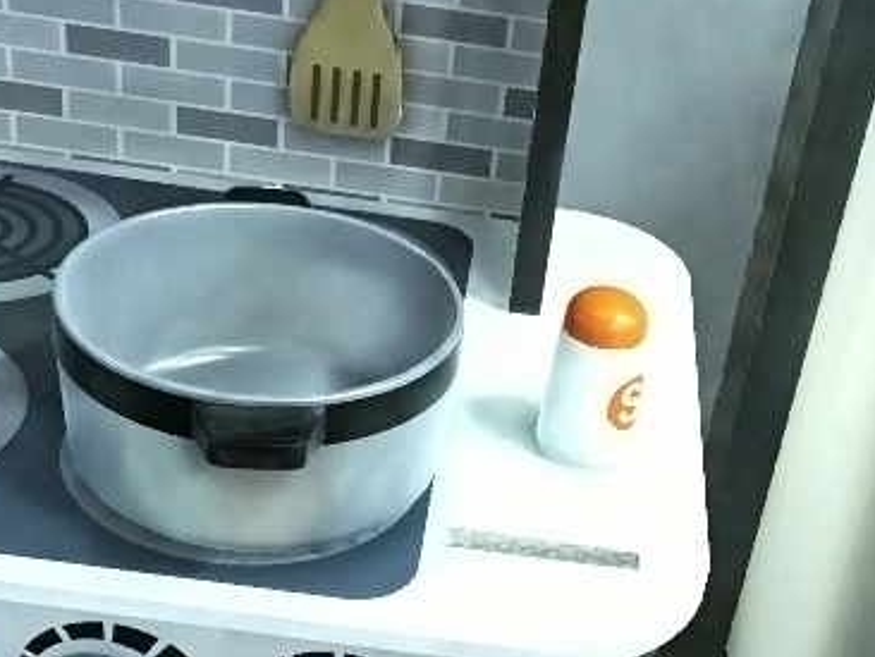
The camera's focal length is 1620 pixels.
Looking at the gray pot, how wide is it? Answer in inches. roughly 4.6 in
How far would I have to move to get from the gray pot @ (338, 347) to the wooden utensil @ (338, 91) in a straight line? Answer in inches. roughly 5.8 in
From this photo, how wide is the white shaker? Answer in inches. roughly 1.2 in
